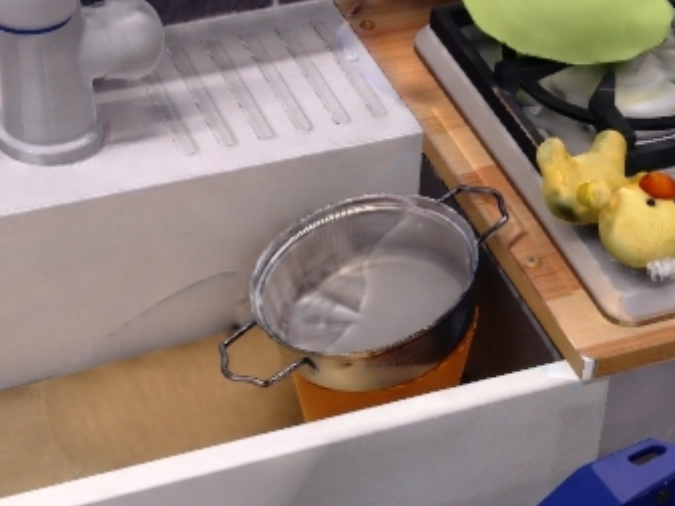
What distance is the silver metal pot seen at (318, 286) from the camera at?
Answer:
0.890 meters
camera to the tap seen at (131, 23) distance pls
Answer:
0.869 meters
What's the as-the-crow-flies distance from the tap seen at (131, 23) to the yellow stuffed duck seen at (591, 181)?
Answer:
0.211 meters
